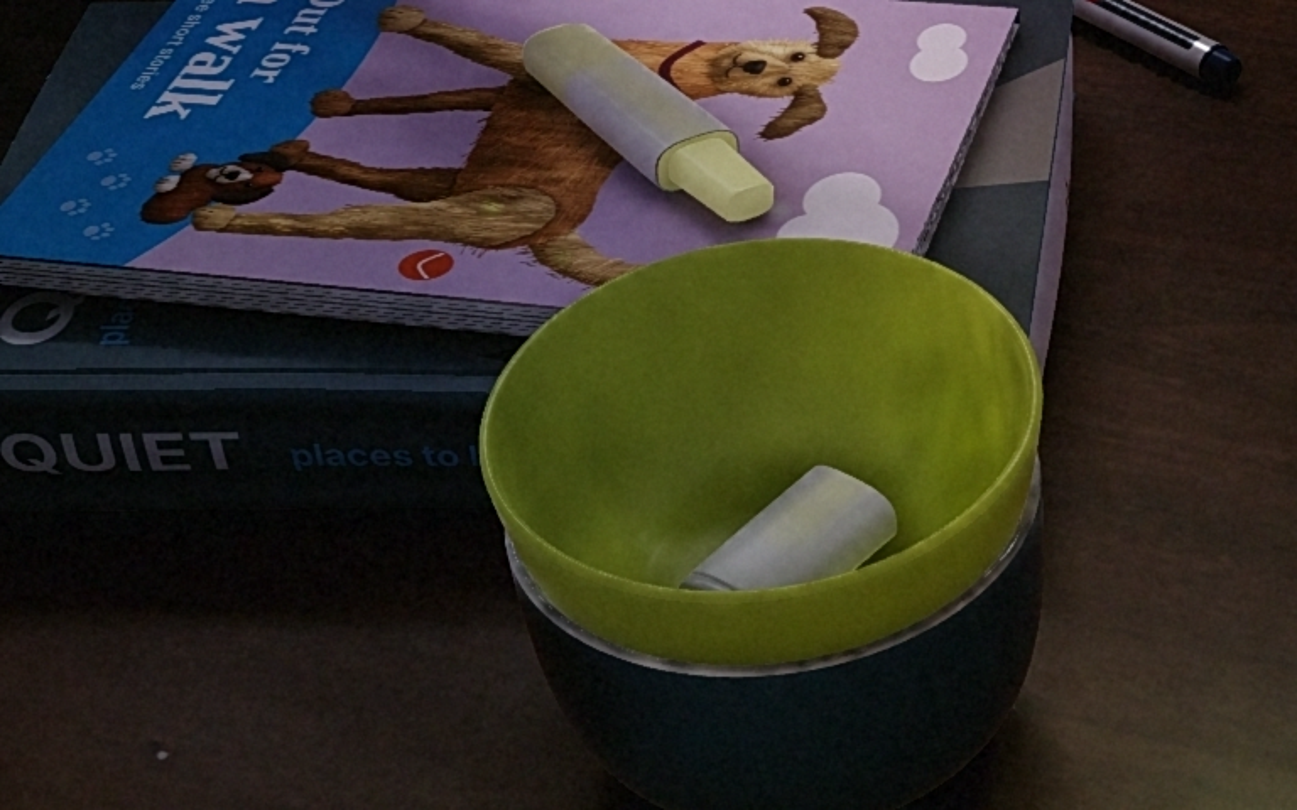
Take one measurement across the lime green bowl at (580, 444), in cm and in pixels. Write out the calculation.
True size ≈ 11.3 cm
Edges: (479, 451), (1036, 451)
Size in the image = 1036 − 479 = 557 px
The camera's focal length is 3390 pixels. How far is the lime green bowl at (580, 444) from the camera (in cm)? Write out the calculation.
Depth = focal length × true size / size in the image = 3390 × 11.3 / 557 = 68.8 cm
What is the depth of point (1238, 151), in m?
0.879
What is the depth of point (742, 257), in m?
0.724
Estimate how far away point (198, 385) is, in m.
0.794
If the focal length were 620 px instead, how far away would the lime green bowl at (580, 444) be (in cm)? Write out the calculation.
Depth = focal length × true size / size in the image = 620 × 11.3 / 557 = 12.6 cm
